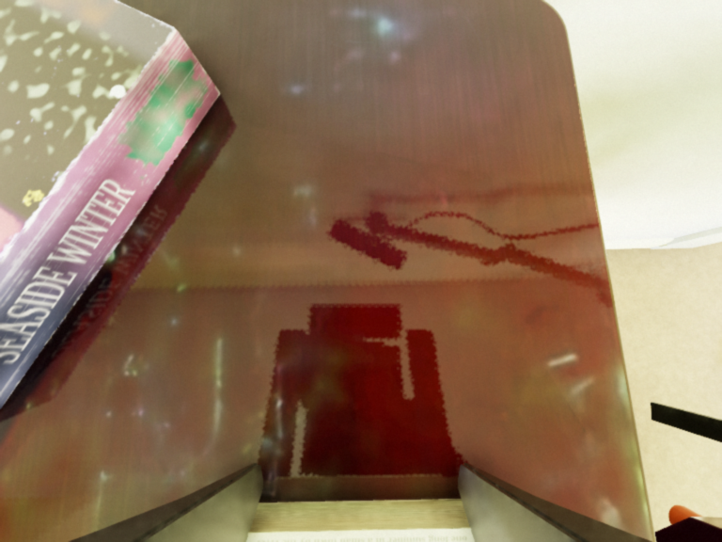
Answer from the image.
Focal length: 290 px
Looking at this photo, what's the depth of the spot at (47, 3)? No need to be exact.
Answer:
11 centimetres
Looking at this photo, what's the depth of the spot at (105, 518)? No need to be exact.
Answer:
11 centimetres
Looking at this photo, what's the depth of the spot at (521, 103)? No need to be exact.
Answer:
14 centimetres
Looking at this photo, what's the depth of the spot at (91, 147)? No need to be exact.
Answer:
10 centimetres
